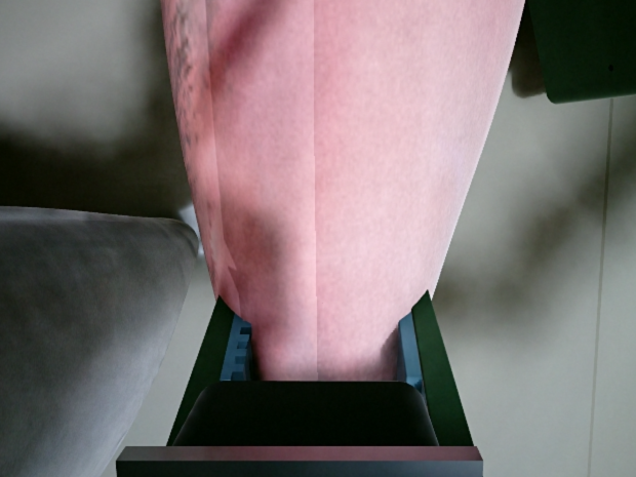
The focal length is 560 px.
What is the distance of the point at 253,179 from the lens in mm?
110

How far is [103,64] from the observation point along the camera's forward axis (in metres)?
0.428

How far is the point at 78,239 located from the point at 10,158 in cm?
18.8

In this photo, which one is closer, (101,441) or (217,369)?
(217,369)

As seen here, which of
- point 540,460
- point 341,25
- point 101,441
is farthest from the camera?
point 540,460

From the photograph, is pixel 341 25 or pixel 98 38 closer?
pixel 341 25

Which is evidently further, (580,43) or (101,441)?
(580,43)

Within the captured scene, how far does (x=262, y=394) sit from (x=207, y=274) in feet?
1.393

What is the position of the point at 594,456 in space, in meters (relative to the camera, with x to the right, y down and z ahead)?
(0.304, 0.240, 0.603)

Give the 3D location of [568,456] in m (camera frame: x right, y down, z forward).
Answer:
(0.271, 0.236, 0.595)

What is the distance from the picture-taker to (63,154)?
431 mm

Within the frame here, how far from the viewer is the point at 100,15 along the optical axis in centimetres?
42.2

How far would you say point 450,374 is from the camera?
0.338 ft

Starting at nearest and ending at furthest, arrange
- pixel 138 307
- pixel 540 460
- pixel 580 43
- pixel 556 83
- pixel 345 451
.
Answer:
pixel 345 451, pixel 138 307, pixel 580 43, pixel 556 83, pixel 540 460

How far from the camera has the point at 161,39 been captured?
1.426ft

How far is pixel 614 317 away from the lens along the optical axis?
1.906 feet

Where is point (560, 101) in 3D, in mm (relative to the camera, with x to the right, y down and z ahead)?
(199, -112, 451)

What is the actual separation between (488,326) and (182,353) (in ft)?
0.957

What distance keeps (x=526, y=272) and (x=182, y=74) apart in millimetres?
491

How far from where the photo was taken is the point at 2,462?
0.202 metres

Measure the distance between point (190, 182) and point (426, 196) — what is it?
0.055m

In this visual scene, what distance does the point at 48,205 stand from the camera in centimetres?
43.4

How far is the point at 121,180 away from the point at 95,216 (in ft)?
0.399
